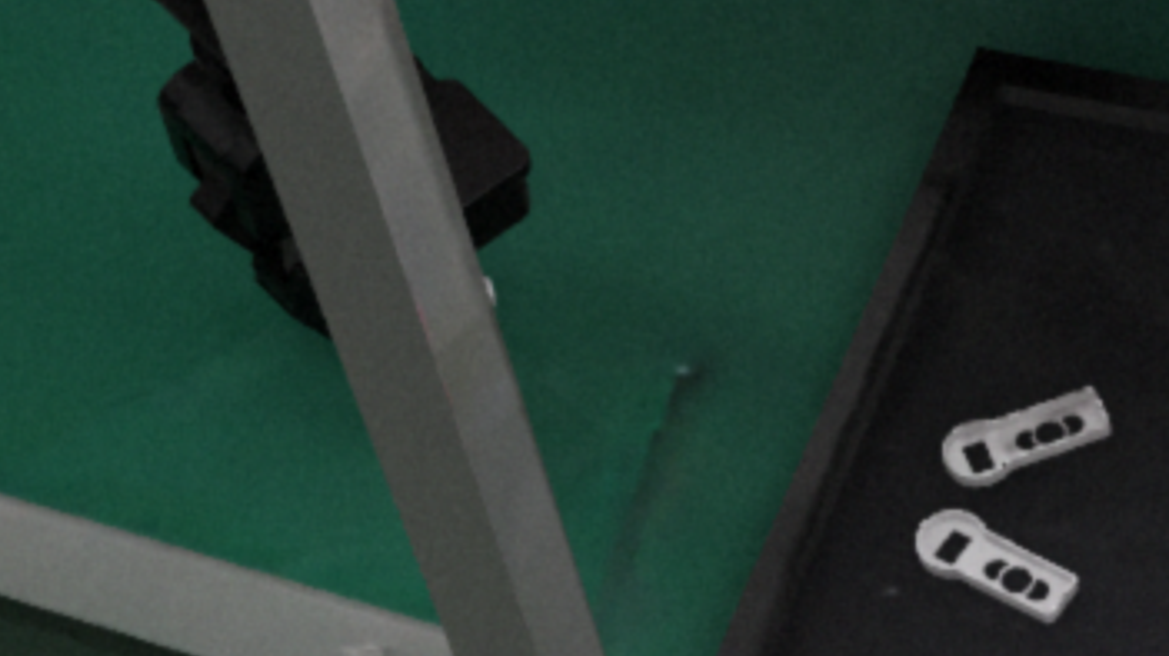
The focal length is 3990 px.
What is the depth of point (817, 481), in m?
1.39
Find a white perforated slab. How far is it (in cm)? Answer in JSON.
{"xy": [1077, 404], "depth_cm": 139.5}
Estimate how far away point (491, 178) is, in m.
1.29
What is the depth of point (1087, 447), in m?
1.39
